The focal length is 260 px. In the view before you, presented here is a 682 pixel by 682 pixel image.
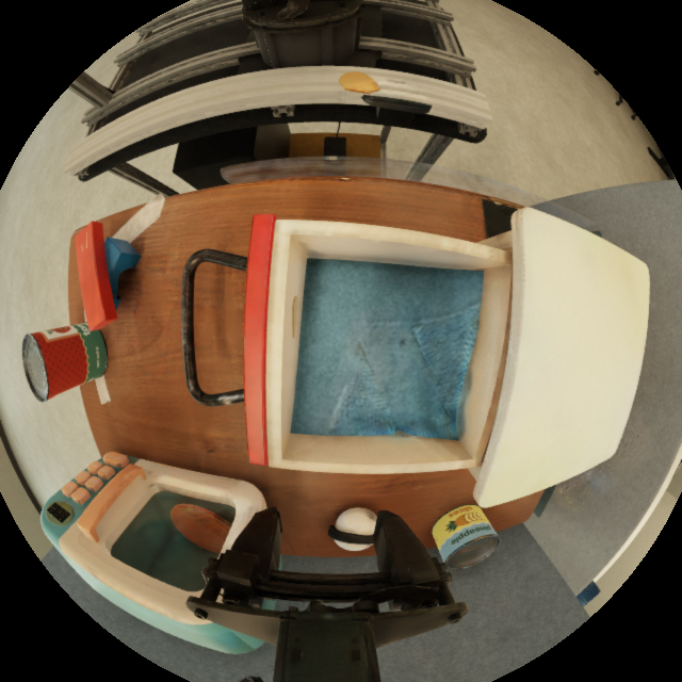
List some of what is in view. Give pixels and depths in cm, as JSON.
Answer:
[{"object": "red block", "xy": [93, 254], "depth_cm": 12.7}, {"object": "blue cloth", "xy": [416, 330], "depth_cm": 14.6}, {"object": "blue block", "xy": [120, 257], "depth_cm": 14.4}, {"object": "white drawer cabinet", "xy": [562, 347], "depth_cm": 8.6}]

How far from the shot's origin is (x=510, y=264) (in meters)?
0.098

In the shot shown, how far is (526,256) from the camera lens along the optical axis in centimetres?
7.9

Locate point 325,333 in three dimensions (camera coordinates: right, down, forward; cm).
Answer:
(-0.9, -0.5, 15.1)

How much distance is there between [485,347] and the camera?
12.0cm

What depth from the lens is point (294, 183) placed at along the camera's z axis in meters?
0.165

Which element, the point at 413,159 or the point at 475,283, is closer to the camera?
the point at 475,283

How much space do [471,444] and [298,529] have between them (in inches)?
8.27

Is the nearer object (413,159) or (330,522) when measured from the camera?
(330,522)

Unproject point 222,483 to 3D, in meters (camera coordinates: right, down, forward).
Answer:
(-0.106, 0.127, 0.188)

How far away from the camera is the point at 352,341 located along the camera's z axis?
0.150 m

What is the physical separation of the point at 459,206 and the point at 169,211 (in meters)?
0.238

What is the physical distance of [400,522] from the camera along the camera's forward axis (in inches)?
3.81

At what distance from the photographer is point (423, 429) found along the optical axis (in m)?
0.143

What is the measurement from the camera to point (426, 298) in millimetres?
143

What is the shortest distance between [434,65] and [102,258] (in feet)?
1.186

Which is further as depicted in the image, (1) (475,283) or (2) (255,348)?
(1) (475,283)

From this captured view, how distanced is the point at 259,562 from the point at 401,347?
13.2 centimetres
